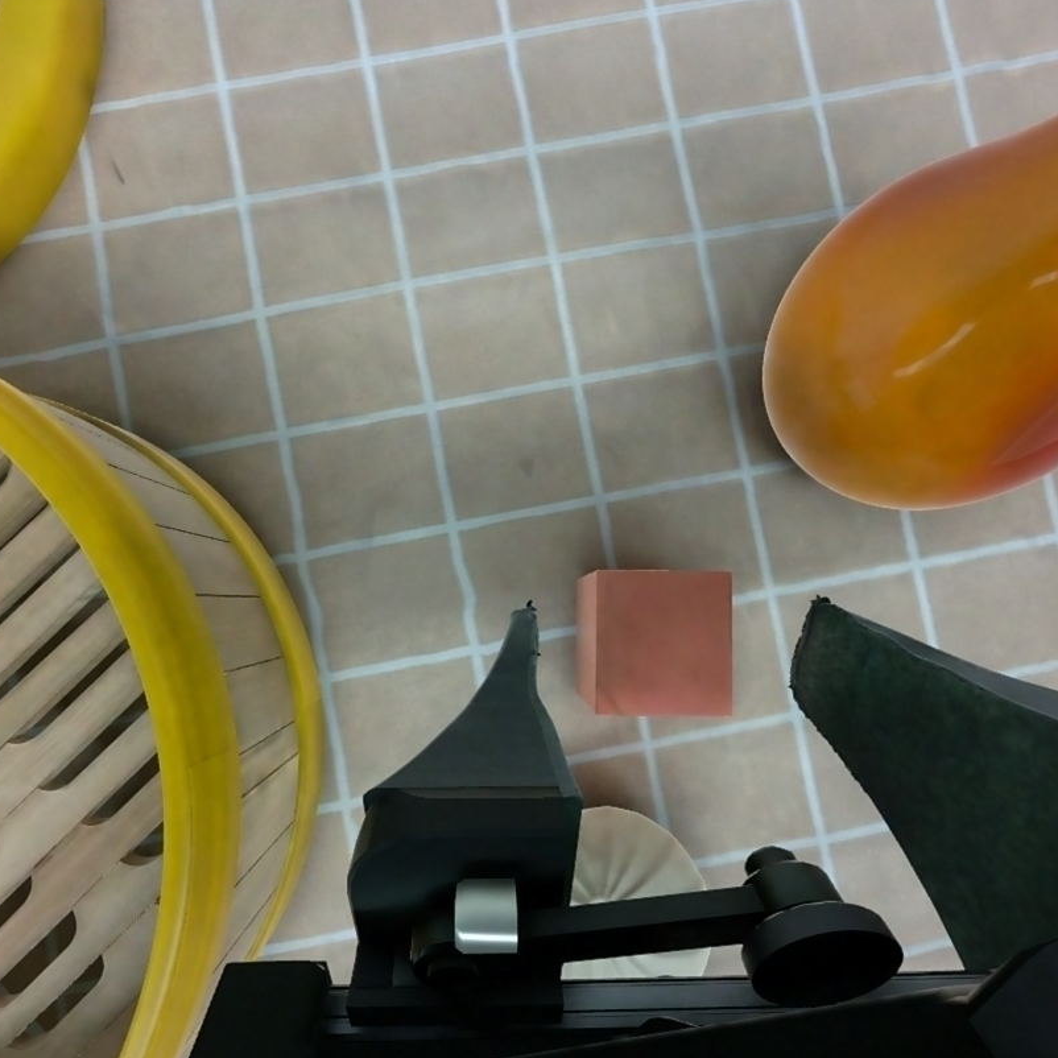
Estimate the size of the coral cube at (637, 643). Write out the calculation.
Actual size ≈ 4.2 cm
Edge pixels: (576, 643), (731, 643)
Size in pixels = 731 − 576 = 155 px
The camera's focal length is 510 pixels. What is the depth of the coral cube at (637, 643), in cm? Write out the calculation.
Distance = focal length × actual size / size in pixels = 510 × 4.2 / 155 = 13.8 cm
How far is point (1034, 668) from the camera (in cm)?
16.0
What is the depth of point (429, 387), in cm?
16.2
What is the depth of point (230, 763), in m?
0.103
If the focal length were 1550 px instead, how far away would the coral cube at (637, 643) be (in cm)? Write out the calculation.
Distance = focal length × actual size / size in pixels = 1550 × 4.2 / 155 = 42.0 cm
